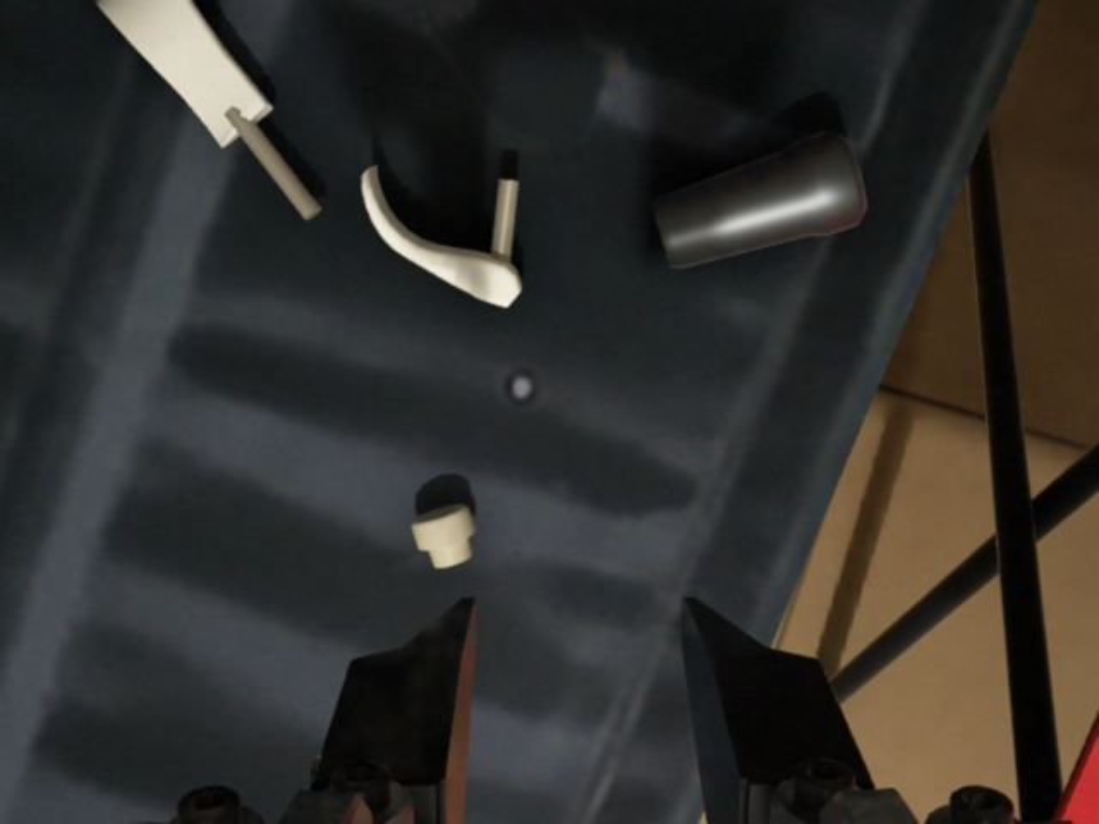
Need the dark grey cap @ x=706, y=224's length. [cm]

3.8 centimeters

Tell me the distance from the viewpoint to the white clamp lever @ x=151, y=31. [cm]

23.6 centimeters

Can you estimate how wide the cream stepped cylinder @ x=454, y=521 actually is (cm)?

1.2 centimeters

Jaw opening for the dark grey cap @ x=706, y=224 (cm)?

1.6 centimeters

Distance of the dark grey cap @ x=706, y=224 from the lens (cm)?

23.7 centimeters

